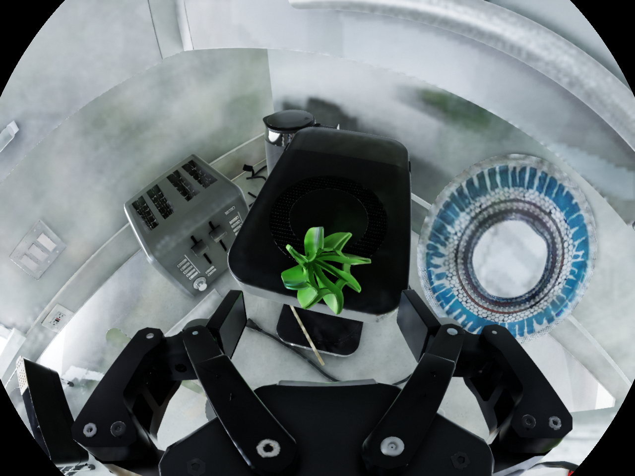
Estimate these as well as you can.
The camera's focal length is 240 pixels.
In the approach direction, what's the distance between the fingertips and the silver toaster at 178,216? Reply in plain English.
Approx. 30.4 centimetres.

How far is the black power cord at 256,327 from my fingertips? Reply in plain English.
My estimate: 39.8 centimetres.

quick one: wrist camera frame, up or down for the fingers to point at the surface at 155,52
Reply in plain English.
It has to go up to point at the surface at 155,52.

how much do we translate the arm in the plane perpendicular to the gripper's axis to target the surface at 407,173
Reply in plain English.
11.0 centimetres to the right and 7.3 centimetres up to line up with the surface at 407,173.

fingertips to the surface at 155,52, forward component along the gripper's axis only? Reply in plain English.
Approx. 10.3 centimetres.

Teleop check — nudging the hand 30 centimetres forward, would it still be short of the surface at 407,173? (yes/no)
no

The gripper needs to line up with the silver toaster at 178,216; what side-to-side move does that take? Reply in plain English.
For the silver toaster at 178,216: 28.5 centimetres to the left.

Tell me whether the surface at 155,52 is left or right of the end effector. Reply in plain English.
My answer: left.

